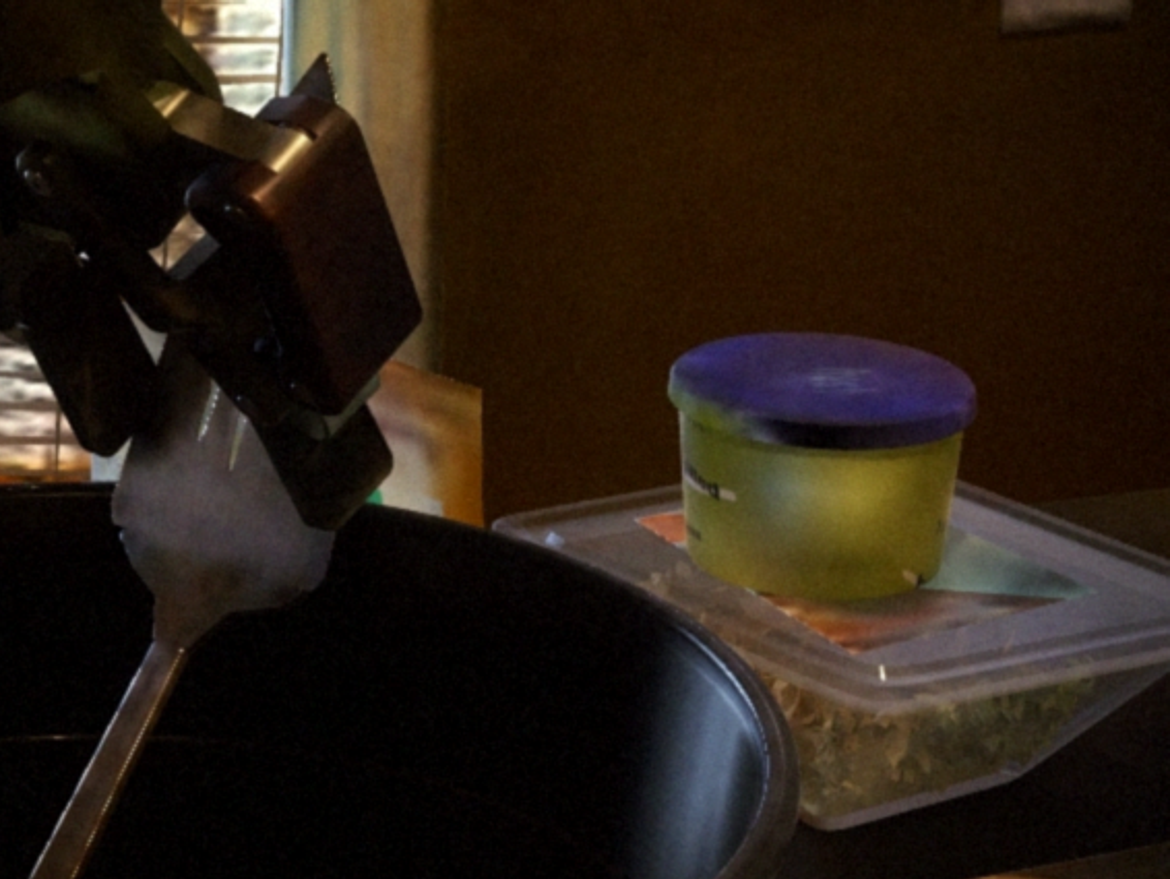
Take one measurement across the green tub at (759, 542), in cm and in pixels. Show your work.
Actual span ≈ 8.5 cm
Edge pixels: (684, 501), (948, 519)
Span in the image = √((948 - 684)² + (519 - 501)²) = 265 px
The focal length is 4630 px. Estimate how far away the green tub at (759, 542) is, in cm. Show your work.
Distance from the camera = focal length × actual span / span in the image = 4630 × 8.5 / 265 = 148.5 cm
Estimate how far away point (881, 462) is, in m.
1.459
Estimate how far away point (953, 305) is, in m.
2.350
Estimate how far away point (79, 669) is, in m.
0.991
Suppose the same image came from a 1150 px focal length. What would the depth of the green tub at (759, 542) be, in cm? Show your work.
Distance from the camera = focal length × actual span / span in the image = 1150 × 8.5 / 265 = 36.9 cm
